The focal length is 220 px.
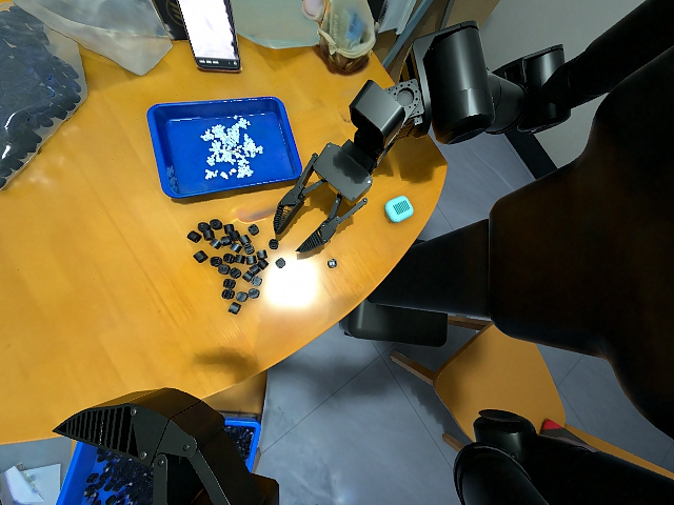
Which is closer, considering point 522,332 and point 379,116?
point 379,116

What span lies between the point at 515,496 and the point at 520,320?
17.9 centimetres

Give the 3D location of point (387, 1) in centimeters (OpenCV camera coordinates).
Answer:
(16.7, -83.9, 73.8)

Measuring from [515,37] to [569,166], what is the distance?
5.751 ft

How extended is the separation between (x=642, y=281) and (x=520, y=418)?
0.831 ft

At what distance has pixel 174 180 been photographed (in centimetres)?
35.2

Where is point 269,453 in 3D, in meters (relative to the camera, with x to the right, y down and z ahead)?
(-0.291, 0.865, 0.948)

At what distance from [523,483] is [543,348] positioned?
1.588 m

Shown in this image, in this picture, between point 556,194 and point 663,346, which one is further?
point 556,194

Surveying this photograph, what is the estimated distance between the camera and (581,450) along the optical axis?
0.857 ft

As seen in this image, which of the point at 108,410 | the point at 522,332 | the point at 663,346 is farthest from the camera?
the point at 522,332

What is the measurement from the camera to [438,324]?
0.952m

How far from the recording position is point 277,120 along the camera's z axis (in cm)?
41.6

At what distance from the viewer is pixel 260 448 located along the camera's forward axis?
94.5cm

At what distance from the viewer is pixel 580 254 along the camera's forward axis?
9.18 inches

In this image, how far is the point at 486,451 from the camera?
0.261 metres

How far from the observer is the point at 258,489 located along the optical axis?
126mm
